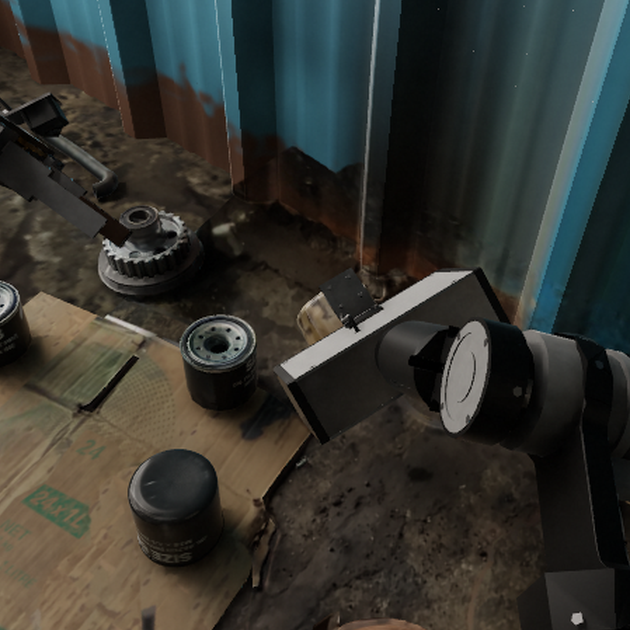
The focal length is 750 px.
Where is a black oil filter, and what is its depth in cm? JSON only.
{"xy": [173, 521], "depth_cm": 53.9}
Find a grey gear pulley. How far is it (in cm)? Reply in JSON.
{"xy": [149, 271], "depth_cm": 78.3}
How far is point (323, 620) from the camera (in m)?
0.545
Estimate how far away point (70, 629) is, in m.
0.543
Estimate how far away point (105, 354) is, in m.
0.730
